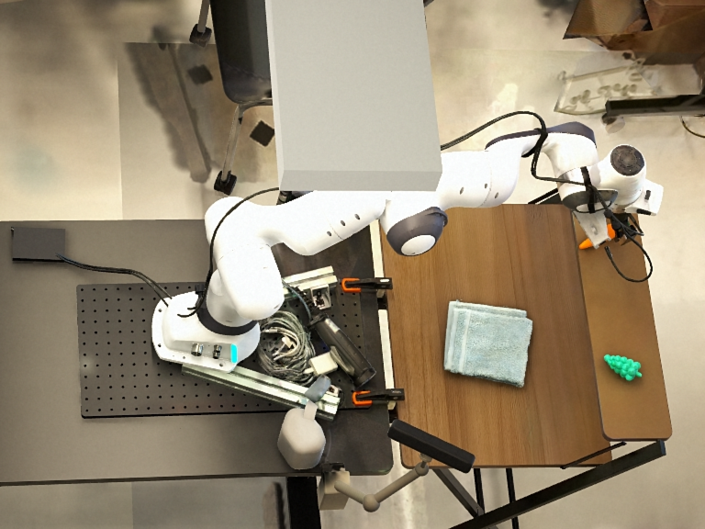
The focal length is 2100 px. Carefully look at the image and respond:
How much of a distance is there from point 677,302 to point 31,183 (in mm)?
1695

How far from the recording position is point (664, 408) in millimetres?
4362

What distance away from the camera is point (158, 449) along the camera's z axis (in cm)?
428.0

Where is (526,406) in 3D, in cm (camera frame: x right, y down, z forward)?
(37.0, 30.2, 445.9)

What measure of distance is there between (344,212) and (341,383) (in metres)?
0.55

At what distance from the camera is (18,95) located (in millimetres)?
5456

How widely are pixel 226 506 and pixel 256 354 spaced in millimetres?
723

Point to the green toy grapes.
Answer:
[616,364]

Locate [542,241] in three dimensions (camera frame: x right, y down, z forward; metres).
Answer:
(0.421, -0.052, 4.659)

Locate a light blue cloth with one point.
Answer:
(501,356)

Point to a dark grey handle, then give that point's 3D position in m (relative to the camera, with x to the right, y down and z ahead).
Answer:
[347, 362], at (-0.011, 0.204, 4.375)

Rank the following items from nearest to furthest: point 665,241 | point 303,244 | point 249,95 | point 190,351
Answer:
point 303,244
point 190,351
point 249,95
point 665,241

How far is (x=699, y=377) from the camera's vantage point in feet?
17.60

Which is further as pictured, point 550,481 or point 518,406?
point 550,481

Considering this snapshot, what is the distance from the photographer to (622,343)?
173.99 inches

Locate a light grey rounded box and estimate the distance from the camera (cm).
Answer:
(306, 435), 423.1 cm

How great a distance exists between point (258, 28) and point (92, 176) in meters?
0.63

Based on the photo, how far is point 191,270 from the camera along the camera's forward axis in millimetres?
4484

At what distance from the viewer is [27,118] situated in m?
5.43

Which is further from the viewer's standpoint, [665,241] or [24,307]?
[665,241]

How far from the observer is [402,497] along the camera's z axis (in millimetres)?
5080

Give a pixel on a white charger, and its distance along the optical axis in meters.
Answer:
(319,365), 4.386 meters
